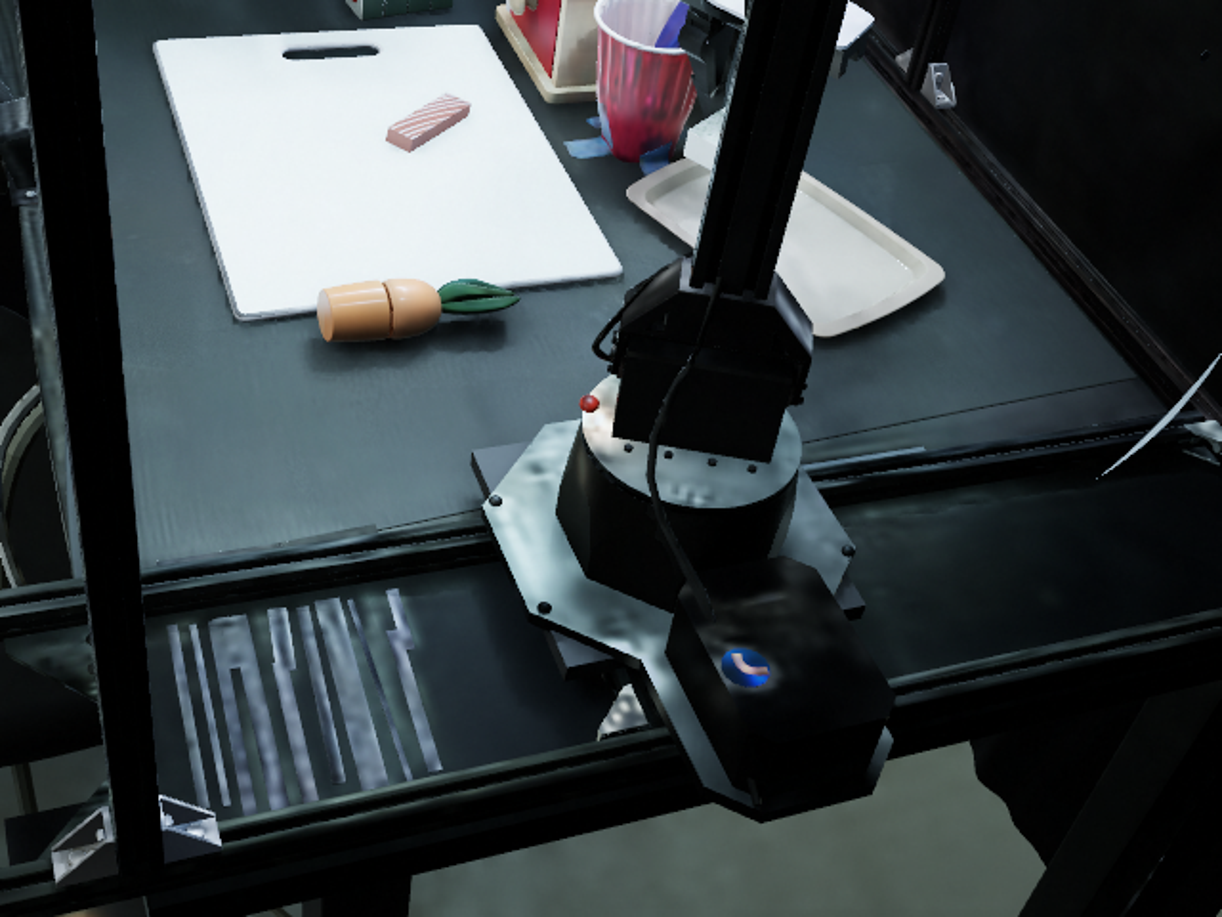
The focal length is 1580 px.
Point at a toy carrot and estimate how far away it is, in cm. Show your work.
Pixel: (421, 312)
Opposite edges: (389, 308), (505, 308)
Apparent size = 505 − 389 = 116 px
Real size ≈ 8.0 cm
Depth = focal length × real size / apparent size = 1580 × 8.0 / 116 = 109.0 cm
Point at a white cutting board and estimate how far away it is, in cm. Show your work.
Pixel: (281, 140)
Opposite edges: (195, 182), (547, 140)
Apparent size = √((547 − 195)² + (182 − 140)²) = 354 px
Real size ≈ 27.7 cm
Depth = focal length × real size / apparent size = 1580 × 27.7 / 354 = 123.6 cm
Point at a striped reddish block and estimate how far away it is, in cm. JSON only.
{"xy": [449, 111], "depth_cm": 125.0}
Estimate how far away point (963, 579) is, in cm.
97.8
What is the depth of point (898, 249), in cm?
121.0
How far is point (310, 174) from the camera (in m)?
1.179
